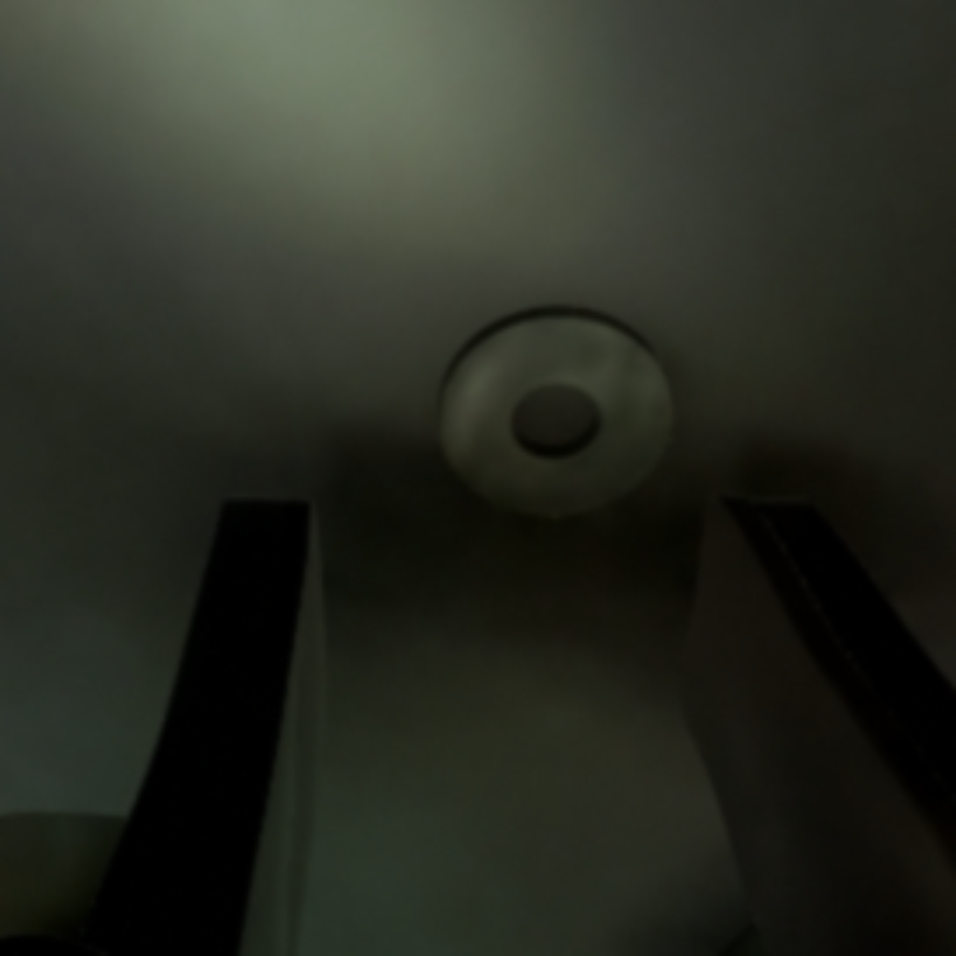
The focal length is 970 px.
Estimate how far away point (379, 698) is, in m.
0.099
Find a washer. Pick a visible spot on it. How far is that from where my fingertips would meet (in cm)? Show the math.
Where the fingertips would meet: at (511, 602), depth ≈ 7.6 cm
Washer: at (492, 442), depth ≈ 7.9 cm
Ahead = object depth - fingertip depth = 7.9 - 7.6 = 0.3 cm
Right of the fingertips ≈ -0.1 cm
Down from the fingertips ≈ -1.2 cm
Total distance = sqrt(ahead^2 + right^2 + down^2) = sqrt(0.3^2 + (-0.1)^2 + (-1.2)^2) = 1.2 cm
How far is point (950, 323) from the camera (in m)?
0.077
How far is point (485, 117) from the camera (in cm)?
6.8
